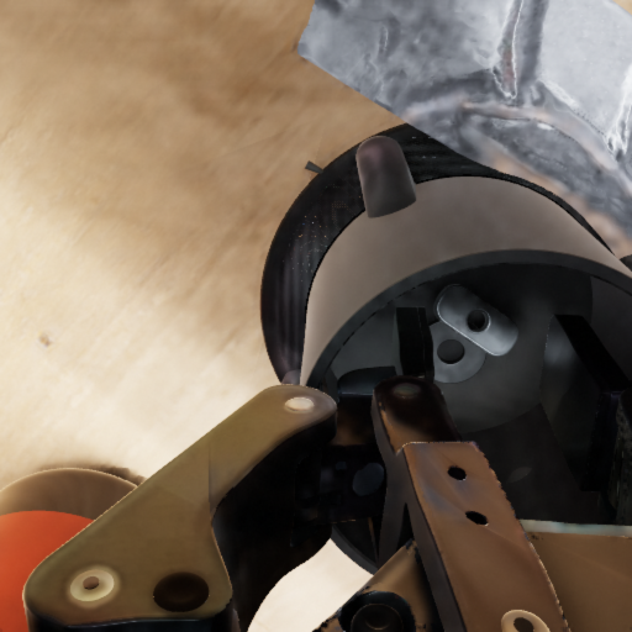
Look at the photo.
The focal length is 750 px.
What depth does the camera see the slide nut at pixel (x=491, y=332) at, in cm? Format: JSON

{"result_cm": 19.6}

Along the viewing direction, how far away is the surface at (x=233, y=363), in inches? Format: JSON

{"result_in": 8.5}

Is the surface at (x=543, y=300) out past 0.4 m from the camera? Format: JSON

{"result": false}

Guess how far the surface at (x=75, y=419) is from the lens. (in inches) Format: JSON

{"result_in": 8.9}

